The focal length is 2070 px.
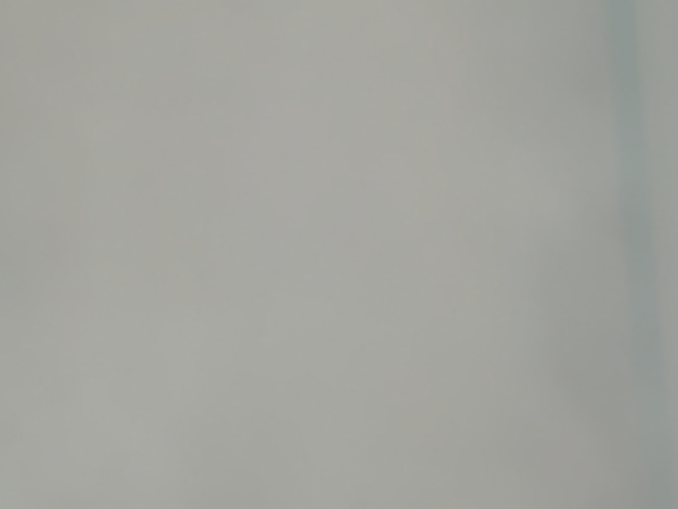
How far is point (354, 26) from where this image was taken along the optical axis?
14.1 cm

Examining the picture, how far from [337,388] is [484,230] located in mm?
15

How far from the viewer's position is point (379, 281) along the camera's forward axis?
0.438ft

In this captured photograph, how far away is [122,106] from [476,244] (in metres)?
0.025

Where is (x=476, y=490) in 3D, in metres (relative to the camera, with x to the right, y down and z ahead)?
(0.008, 0.014, 0.129)

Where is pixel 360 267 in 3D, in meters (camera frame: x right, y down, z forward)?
(0.001, 0.001, 0.134)

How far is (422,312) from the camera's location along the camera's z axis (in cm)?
13.3

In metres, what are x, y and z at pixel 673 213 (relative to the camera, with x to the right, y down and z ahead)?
(0.022, -0.003, 0.137)

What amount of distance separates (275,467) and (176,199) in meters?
0.019

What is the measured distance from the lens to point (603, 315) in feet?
0.439

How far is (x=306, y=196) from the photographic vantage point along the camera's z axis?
0.135m

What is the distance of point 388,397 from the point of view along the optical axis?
0.131m

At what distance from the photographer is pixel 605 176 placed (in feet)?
0.451

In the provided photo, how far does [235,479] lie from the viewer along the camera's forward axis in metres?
0.128

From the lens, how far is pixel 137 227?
5.26 inches
